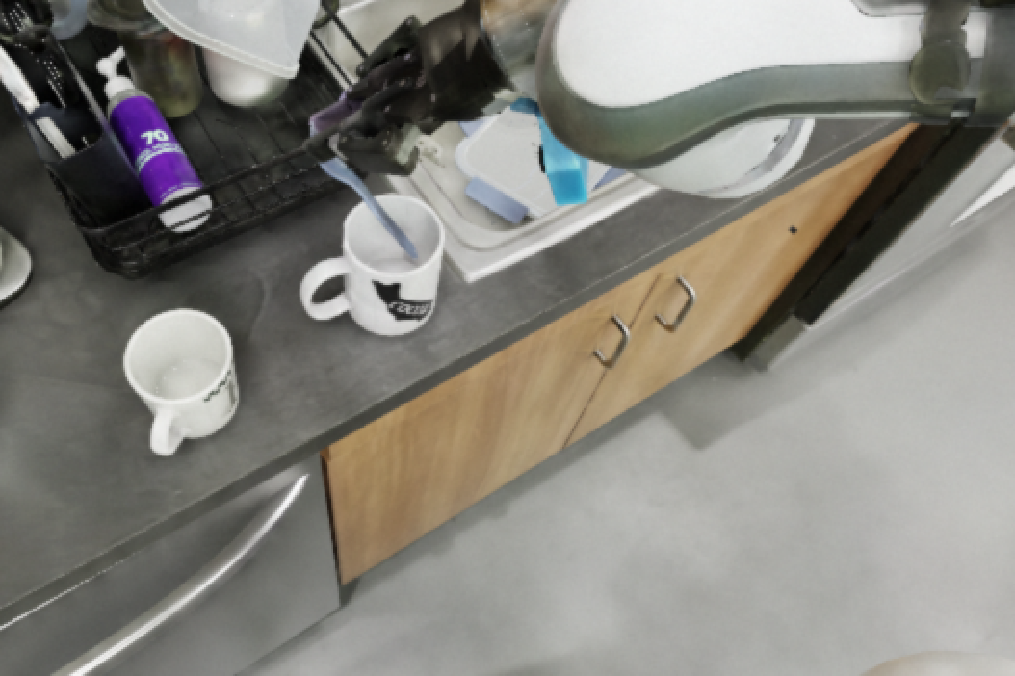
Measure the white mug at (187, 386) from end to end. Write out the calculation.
Actual size ≈ 11.2 cm
Edge pixels: (162, 312), (205, 435)
Size in the image = √((205 − 162)² + (435 − 312)²) = 130 px
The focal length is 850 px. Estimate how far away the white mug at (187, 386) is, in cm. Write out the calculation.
Distance = focal length × actual size ÷ size in the image = 850 × 11.2 ÷ 130 = 73.2 cm
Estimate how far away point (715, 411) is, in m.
1.704
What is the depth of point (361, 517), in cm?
110.9
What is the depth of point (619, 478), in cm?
162.2
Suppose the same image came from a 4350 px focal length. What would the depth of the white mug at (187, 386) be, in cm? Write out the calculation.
Distance = focal length × actual size ÷ size in the image = 4350 × 11.2 ÷ 130 = 374.8 cm
